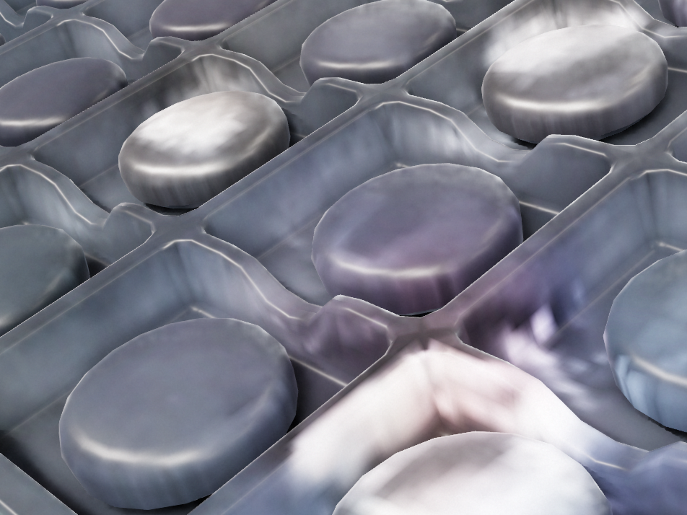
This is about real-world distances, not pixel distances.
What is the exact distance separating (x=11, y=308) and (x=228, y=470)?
0.072 m

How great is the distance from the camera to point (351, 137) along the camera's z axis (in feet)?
0.890

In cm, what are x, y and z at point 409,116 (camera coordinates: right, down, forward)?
(1.4, -3.1, 27.1)

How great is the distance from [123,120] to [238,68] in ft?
0.105

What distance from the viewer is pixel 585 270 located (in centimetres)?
21.9

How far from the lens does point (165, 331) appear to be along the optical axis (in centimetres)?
22.5

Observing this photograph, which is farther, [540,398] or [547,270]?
[547,270]

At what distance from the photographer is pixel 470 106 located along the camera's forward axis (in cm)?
29.2

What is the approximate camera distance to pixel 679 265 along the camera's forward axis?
0.202m

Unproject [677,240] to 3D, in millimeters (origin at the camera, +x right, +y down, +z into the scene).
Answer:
(62, -3, 227)

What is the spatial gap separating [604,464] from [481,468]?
0.018 metres

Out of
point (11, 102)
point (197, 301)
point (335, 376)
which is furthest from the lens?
point (11, 102)

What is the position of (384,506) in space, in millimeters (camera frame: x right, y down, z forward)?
(6, 35, 173)

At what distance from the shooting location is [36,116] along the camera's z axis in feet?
1.067

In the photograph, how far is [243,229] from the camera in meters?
0.257

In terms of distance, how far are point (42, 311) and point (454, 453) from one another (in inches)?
3.70

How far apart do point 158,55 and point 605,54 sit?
0.430ft

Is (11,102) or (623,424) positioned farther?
(11,102)

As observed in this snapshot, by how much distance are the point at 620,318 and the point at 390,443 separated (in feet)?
0.137

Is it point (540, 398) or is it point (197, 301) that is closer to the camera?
point (540, 398)

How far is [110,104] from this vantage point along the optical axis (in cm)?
31.2

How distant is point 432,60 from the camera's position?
0.934 ft

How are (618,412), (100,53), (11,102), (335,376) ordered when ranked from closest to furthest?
(618,412)
(335,376)
(11,102)
(100,53)
